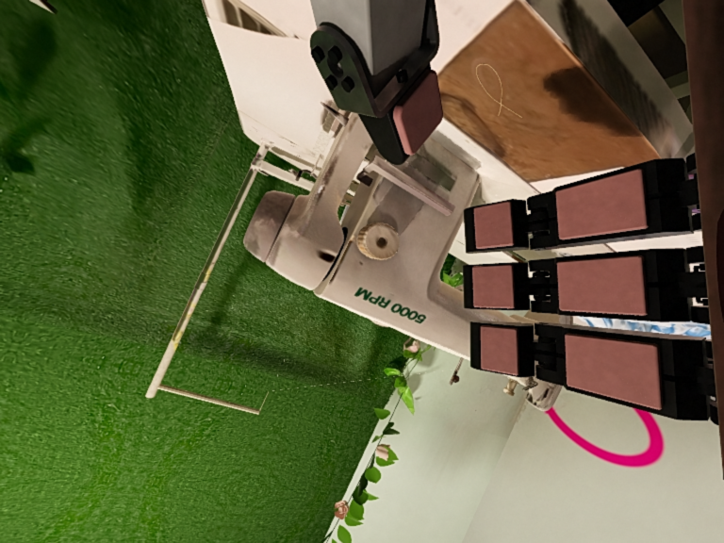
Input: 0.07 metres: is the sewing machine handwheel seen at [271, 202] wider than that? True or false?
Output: false
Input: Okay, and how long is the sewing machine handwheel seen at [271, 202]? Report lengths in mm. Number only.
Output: 74
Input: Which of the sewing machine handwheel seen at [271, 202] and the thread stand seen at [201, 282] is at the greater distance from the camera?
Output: thread stand
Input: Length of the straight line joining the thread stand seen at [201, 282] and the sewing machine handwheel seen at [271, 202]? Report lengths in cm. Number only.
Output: 36.6
